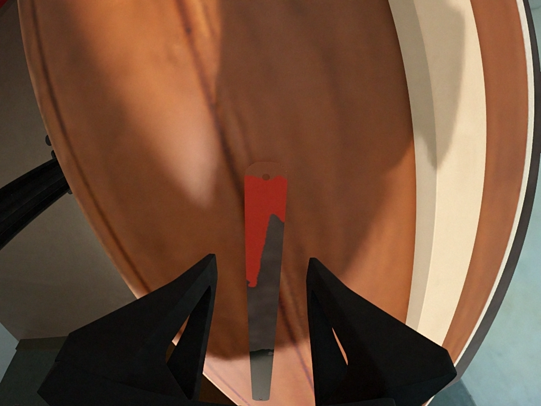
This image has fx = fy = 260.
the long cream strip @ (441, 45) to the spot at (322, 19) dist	5.3cm
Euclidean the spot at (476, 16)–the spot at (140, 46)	17.8cm
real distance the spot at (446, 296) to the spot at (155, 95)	21.6cm
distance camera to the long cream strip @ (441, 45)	7.7cm
